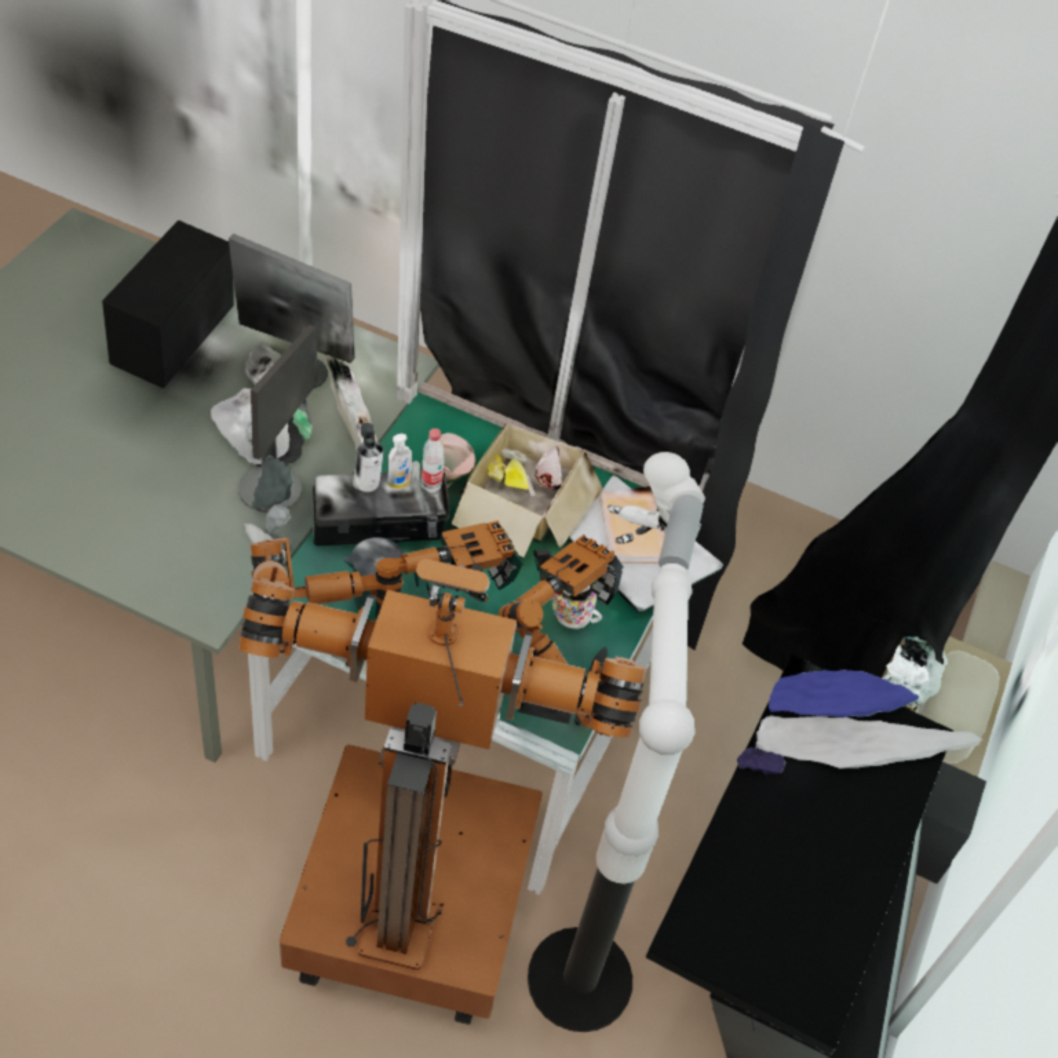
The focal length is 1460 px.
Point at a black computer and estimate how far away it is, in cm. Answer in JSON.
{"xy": [183, 273], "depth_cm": 435.9}
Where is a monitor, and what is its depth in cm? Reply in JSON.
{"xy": [289, 283], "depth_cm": 420.1}
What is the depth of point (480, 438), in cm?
440.5
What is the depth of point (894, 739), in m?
3.854
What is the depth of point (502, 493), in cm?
419.7
